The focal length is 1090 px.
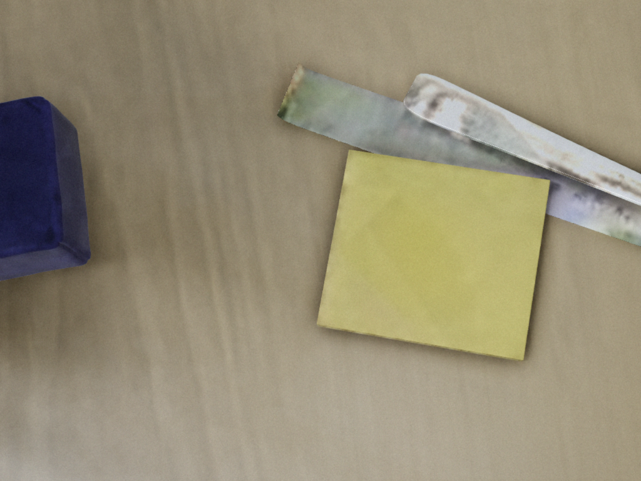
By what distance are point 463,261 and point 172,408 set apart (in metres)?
0.11

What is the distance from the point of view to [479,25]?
0.39 m

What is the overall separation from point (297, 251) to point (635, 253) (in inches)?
4.51

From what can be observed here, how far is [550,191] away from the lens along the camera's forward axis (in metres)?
0.37

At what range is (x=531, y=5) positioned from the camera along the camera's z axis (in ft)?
1.27

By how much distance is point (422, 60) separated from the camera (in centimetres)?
38.8

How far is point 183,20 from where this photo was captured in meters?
0.40

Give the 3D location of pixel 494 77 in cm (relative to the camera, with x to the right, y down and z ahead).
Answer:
(6.1, -5.7, 38.4)

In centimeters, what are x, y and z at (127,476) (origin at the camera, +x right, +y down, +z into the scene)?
(-6.5, 8.0, 36.8)

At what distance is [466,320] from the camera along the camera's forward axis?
36.2 centimetres

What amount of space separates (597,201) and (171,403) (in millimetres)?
160

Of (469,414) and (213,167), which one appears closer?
(469,414)

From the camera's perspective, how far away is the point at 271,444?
0.37 m

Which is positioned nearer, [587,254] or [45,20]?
[587,254]

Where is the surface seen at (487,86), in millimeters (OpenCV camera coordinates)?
(59, -54, 384)

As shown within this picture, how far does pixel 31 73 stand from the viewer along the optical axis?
1.316 ft

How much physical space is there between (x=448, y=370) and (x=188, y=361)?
88 millimetres

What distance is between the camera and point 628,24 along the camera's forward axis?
1.257ft

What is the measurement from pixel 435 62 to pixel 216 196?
3.58 inches

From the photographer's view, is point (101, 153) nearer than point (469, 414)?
No

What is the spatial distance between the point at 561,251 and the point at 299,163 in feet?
0.31
